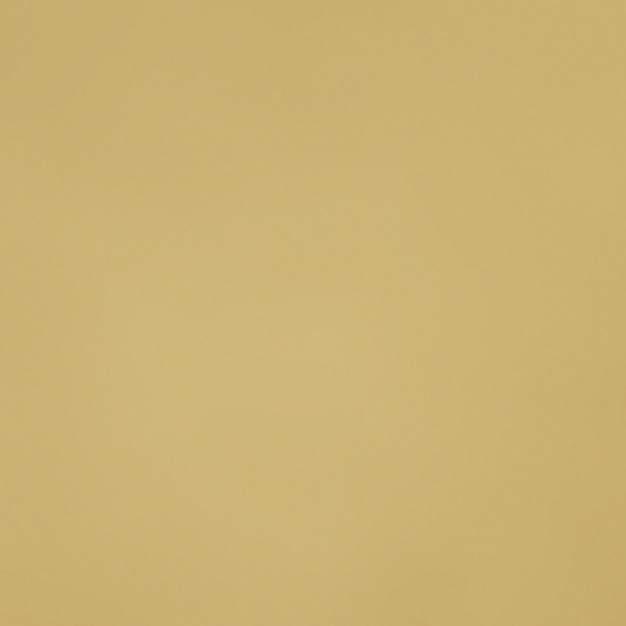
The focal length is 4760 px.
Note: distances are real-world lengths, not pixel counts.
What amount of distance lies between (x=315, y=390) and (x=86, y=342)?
2.2cm

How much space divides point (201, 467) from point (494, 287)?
1.56 inches

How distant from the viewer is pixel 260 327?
436mm

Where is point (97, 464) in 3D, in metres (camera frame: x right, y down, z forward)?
(-0.020, 0.014, 0.453)

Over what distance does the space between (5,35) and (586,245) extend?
0.180 feet

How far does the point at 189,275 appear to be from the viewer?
0.434 m

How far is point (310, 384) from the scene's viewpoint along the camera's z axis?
1.439 feet

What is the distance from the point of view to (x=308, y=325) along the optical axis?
434mm

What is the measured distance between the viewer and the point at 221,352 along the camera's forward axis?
0.439m

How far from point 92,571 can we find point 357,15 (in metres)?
0.077

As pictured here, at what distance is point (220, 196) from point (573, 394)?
1.44 inches

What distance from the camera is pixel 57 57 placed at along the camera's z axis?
42.2cm

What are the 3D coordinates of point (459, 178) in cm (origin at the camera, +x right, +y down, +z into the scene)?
(1.3, -1.2, 41.8)

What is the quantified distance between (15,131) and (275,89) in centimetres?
2.6

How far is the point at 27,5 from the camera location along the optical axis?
0.420m

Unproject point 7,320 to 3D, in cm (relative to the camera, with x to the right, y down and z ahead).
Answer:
(-2.9, 0.1, 44.4)

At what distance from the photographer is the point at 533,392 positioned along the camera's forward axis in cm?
43.2

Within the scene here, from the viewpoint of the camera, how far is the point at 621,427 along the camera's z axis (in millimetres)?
431
